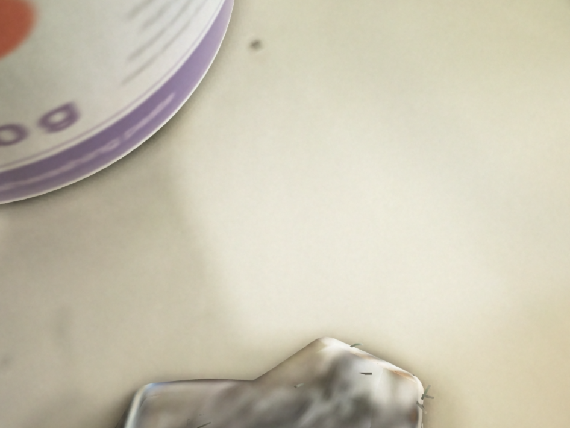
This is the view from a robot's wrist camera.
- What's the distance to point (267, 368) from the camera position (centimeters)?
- 11.9 cm
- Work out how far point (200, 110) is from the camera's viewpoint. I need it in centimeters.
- 13.2 cm
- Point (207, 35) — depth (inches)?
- 4.6 in
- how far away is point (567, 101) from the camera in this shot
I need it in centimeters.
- 13.4 cm
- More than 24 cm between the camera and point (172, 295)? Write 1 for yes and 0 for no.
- 0
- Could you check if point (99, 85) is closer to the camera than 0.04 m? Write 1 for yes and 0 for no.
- 0
